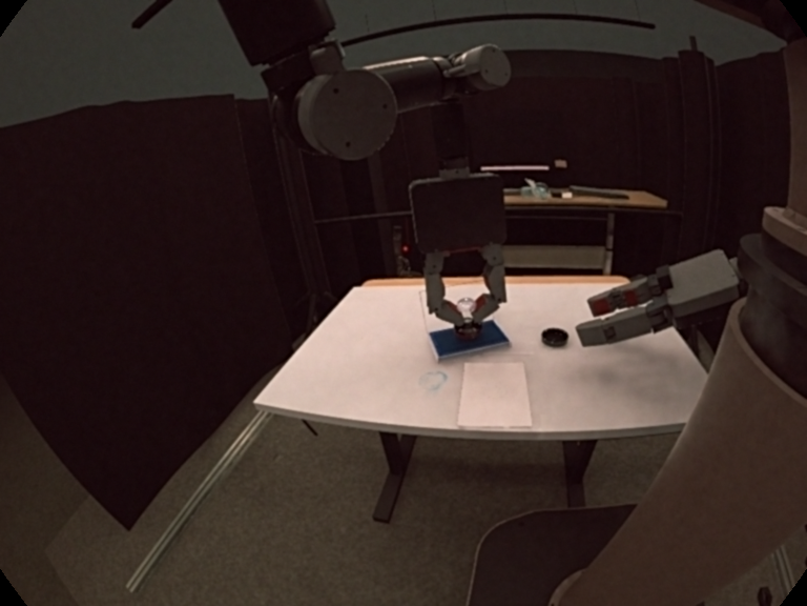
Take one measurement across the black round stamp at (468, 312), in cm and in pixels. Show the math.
Real size: about 7.2 cm
Endpoints: (468, 298), (468, 338)
Size in pixels = 338 - 298 = 40 px
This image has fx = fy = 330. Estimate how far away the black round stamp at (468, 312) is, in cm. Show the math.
Distance from the camera = focal length * real size / size in pixels = 330 * 7.2 / 40 = 59.4 cm
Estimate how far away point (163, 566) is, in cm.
64.6
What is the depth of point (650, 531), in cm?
18.4
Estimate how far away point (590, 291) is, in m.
0.724
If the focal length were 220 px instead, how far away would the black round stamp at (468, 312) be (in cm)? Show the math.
Distance from the camera = focal length * real size / size in pixels = 220 * 7.2 / 40 = 39.6 cm
